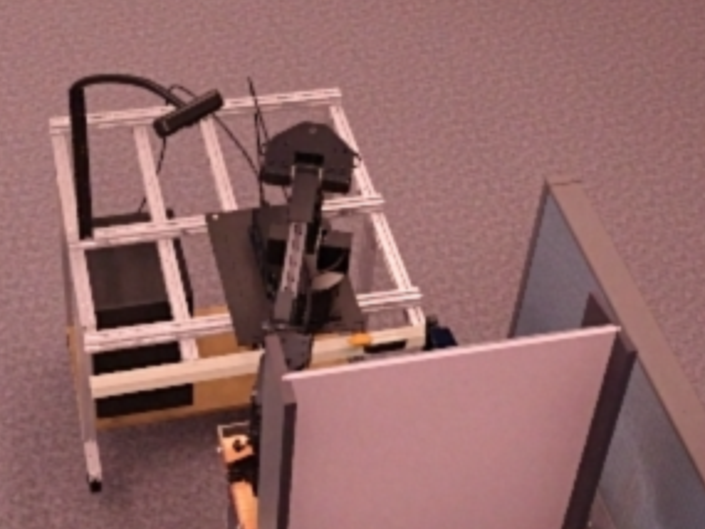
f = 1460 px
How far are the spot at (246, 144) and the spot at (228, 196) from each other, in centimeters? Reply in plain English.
I'd say 89cm.

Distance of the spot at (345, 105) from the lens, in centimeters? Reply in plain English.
I'd say 316cm.

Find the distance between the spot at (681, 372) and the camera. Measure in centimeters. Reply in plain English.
Approximately 164cm.

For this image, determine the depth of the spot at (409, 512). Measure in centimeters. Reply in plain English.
The camera is 157cm from the spot at (409, 512).

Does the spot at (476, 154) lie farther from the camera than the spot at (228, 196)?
Yep

